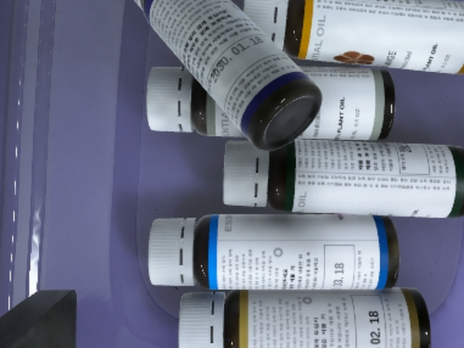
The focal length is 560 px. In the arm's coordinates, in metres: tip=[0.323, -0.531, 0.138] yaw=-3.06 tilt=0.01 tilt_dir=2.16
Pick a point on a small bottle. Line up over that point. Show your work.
Small bottle: at (346, 247)
Going straight down, the gripper lands at: (274, 269)
Offset right in the picture ≈ 0.023 m
Offset up in the picture ≈ 0.006 m
Picture right, in the arm's axes = (cos(yaw), sin(yaw)) = (cos(-3.06), sin(-3.06)) = (-0.997, -0.082)
Picture up, in the arm's axes = (-sin(yaw), cos(yaw)) = (0.082, -0.997)
Move = offset right × picture right + offset up × picture up = 0.023 × (-0.997, -0.082) + 0.006 × (0.082, -0.997) = (-0.022, -0.008) m
New position = tip + move = (0.323, -0.531) + (-0.022, -0.008) = (0.301, -0.539) m
Length of the move = √((-0.022)² + (-0.008)²) = 0.023 m
Lined up before moving (within 0.02 m)? 0.023 ≥ 0.02, so no
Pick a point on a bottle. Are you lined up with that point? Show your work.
Bottle: at (426, 49)
Going straight down, the gripper lands at: (274, 269)
Offset right in the picture ≈ 0.049 m
Offset up in the picture ≈ 0.068 m
Picture right, in the arm's axes = (cos(yaw), sin(yaw)) = (cos(-3.06), sin(-3.06)) = (-0.997, -0.082)
Picture up, in the arm's axes = (-sin(yaw), cos(yaw)) = (0.082, -0.997)
Move = offset right × picture right + offset up × picture up = 0.049 × (-0.997, -0.082) + 0.068 × (0.082, -0.997) = (-0.043, -0.072) m
New position = tip + move = (0.323, -0.531) + (-0.043, -0.072) = (0.280, -0.603) m
Length of the move = √((-0.043)² + (-0.072)²) = 0.084 m
Lined up (within 0.02 m)? 0.084 ≥ 0.02, so no
